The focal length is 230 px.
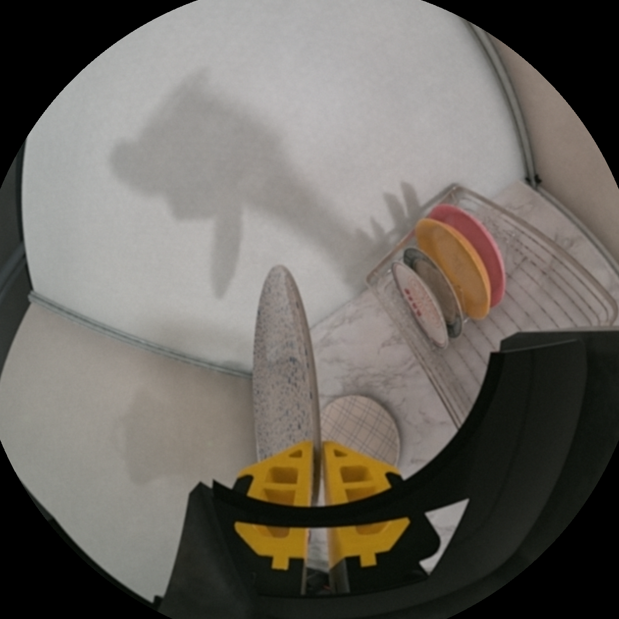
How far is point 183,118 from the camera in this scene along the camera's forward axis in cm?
23.4

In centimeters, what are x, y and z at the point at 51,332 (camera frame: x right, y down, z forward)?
(-84.4, 6.8, 40.6)

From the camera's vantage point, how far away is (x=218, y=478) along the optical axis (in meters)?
0.597

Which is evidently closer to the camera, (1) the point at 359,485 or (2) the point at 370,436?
(1) the point at 359,485

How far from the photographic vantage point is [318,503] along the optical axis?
0.449m

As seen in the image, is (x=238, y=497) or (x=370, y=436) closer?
(x=238, y=497)

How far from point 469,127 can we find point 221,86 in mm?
446

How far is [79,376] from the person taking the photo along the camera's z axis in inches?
17.17

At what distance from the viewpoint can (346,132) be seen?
0.981ft

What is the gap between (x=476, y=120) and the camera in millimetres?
255

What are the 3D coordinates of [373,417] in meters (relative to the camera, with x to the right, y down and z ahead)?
(0.137, 0.232, 0.443)

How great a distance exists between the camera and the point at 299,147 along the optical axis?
12.41 inches

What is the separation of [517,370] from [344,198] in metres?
0.451

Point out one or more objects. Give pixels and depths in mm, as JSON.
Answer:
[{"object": "metal wire dish rack", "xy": [377, 266], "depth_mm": 466}, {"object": "large grey speckled plate", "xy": [296, 398], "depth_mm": 148}]

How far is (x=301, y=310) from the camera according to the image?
0.376 feet

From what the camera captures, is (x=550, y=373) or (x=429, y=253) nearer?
(x=550, y=373)

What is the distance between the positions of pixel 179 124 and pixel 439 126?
44.7 cm

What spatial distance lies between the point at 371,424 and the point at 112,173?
72.8cm
